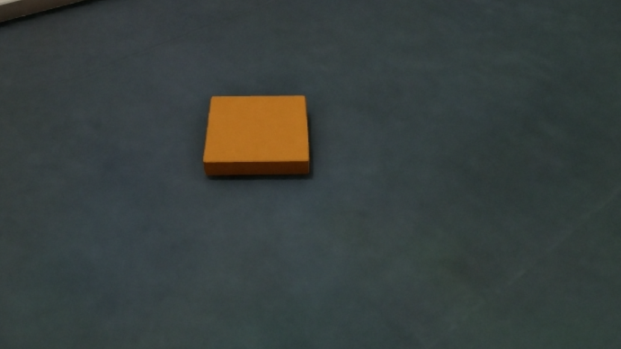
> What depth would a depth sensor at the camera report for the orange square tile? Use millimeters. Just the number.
154
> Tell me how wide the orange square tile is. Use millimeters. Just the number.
26
